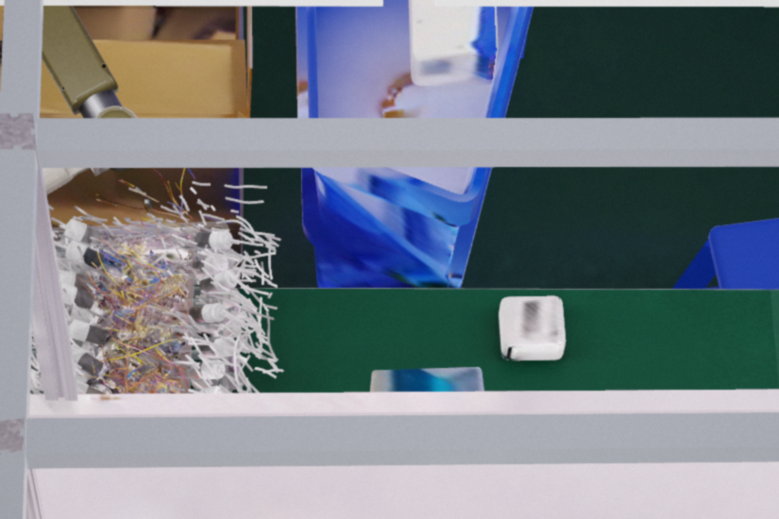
**Question:** How wide is the white rounded cube located at (531, 321) where the fingers would close on it?
**Answer:** The width across the white rounded cube located at (531, 321) works out to 0.10 metres.

**Question:** Report the depth value at the white rounded cube located at (531, 321).
**Answer:** From the lens, the white rounded cube located at (531, 321) is about 4.44 metres away.

